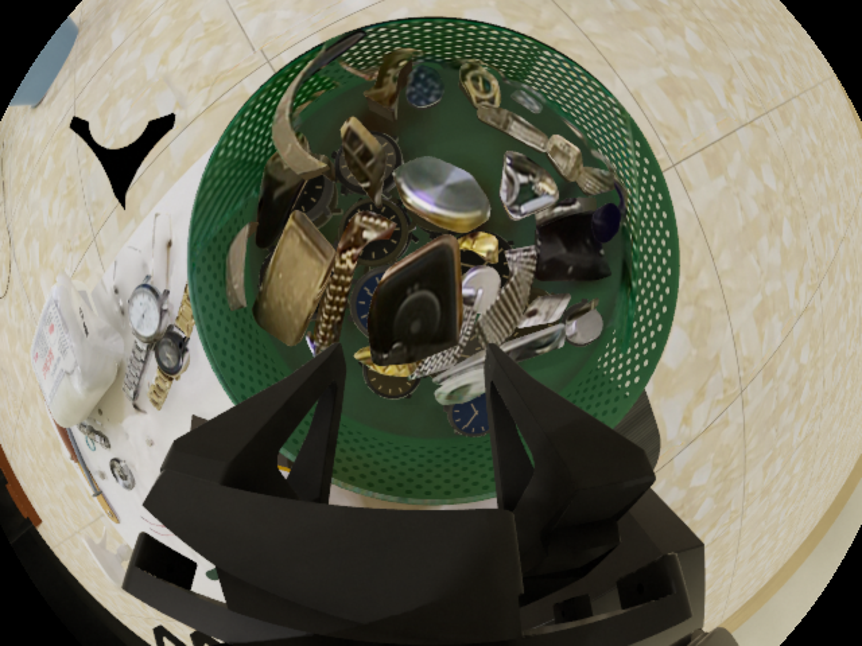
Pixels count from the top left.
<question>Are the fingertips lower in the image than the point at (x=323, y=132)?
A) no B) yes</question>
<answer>B) yes</answer>
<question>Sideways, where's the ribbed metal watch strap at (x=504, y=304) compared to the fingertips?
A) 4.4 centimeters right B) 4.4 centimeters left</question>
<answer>A) 4.4 centimeters right</answer>
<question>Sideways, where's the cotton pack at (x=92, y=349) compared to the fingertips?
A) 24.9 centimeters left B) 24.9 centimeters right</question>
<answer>A) 24.9 centimeters left</answer>
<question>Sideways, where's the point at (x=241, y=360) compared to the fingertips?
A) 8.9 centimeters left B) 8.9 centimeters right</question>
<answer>A) 8.9 centimeters left</answer>
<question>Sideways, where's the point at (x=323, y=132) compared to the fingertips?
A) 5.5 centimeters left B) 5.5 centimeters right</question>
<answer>A) 5.5 centimeters left</answer>
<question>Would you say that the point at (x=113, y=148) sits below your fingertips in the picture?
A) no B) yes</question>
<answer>A) no</answer>
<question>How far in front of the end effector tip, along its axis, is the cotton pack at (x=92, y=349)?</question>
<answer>1.7 centimeters</answer>
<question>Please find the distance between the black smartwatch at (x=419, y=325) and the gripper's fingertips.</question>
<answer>2.4 centimeters</answer>
